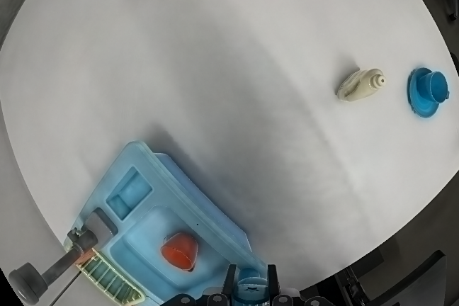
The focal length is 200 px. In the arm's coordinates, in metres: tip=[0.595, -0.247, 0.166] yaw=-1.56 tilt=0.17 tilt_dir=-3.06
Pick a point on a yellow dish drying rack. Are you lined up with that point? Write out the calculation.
Yellow dish drying rack: at (108, 261)
Where the gripper would land: (255, 184)
Gap right in the image ≈ -0.263 m
Gap up in the image ≈ -0.130 m
Image right, in the arm's axes = (cos(yaw), sin(yaw)) = (cos(-1.56), sin(-1.56)) = (0.011, -1.000)
Image up, in the arm's axes = (-sin(yaw), cos(yaw)) = (1.000, 0.011)
Move = gap right × image right + gap up × image up = -0.263 × (0.011, -1.000) + (-0.130) × (1.000, 0.011) = (-0.133, 0.262) m
Goal = tip + move = (0.595, -0.247) + (-0.133, 0.262) = (0.462, 0.015) m
Length of the move = √((-0.133)² + 0.262²) = 0.294 m
Lined up (within 0.02 m)? 0.294 ≥ 0.02, so no
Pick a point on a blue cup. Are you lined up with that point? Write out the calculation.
Blue cup: at (435, 85)
Where the gripper would land: (255, 184)
Gap right in the image ≈ 0.351 m
Gap up in the image ≈ 0.178 m
Image right, in the arm's axes = (cos(yaw), sin(yaw)) = (cos(-1.56), sin(-1.56)) = (0.011, -1.000)
Image up, in the arm's axes = (-sin(yaw), cos(yaw)) = (1.000, 0.011)
Move = gap right × image right + gap up × image up = 0.351 × (0.011, -1.000) + 0.178 × (1.000, 0.011) = (0.182, -0.349) m
Goal = tip + move = (0.595, -0.247) + (0.182, -0.349) = (0.777, -0.596) m
Length of the move = √(0.182² + (-0.349)²) = 0.394 m
Lined up (within 0.02 m)? 0.394 ≥ 0.02, so no
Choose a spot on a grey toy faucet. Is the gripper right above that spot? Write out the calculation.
Grey toy faucet: at (104, 232)
Where the gripper would land: (255, 184)
Gap right in the image ≈ -0.226 m
Gap up in the image ≈ -0.049 m
Image right, in the arm's axes = (cos(yaw), sin(yaw)) = (cos(-1.56), sin(-1.56)) = (0.011, -1.000)
Image up, in the arm's axes = (-sin(yaw), cos(yaw)) = (1.000, 0.011)
Move = gap right × image right + gap up × image up = -0.226 × (0.011, -1.000) + (-0.049) × (1.000, 0.011) = (-0.051, 0.225) m
Goal = tip + move = (0.595, -0.247) + (-0.051, 0.225) = (0.544, -0.022) m
Length of the move = √((-0.051)² + 0.225²) = 0.231 m
Lined up (within 0.02 m)? 0.231 ≥ 0.02, so no
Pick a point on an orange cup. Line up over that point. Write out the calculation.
Orange cup: at (185, 252)
Where the gripper would land: (255, 184)
Gap right in the image ≈ -0.103 m
Gap up in the image ≈ -0.083 m
Image right, in the arm's axes = (cos(yaw), sin(yaw)) = (cos(-1.56), sin(-1.56)) = (0.011, -1.000)
Image up, in the arm's axes = (-sin(yaw), cos(yaw)) = (1.000, 0.011)
Move = gap right × image right + gap up × image up = -0.103 × (0.011, -1.000) + (-0.083) × (1.000, 0.011) = (-0.084, 0.102) m
Goal = tip + move = (0.595, -0.247) + (-0.084, 0.102) = (0.511, -0.145) m
Length of the move = √((-0.084)² + 0.102²) = 0.132 m
Lined up before the move (within 0.02 m)? 0.132 ≥ 0.02, so no
